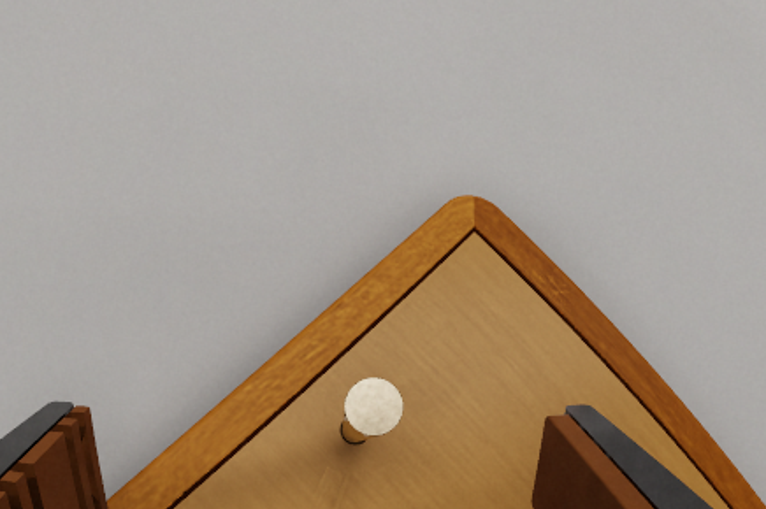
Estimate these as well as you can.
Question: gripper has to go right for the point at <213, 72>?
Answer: No.

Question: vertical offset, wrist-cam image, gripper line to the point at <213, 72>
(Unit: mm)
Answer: Should be 70mm up.

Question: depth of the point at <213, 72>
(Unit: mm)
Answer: The depth is 156mm.

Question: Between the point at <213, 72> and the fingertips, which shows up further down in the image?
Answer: In the image, the fingertips appear further down.

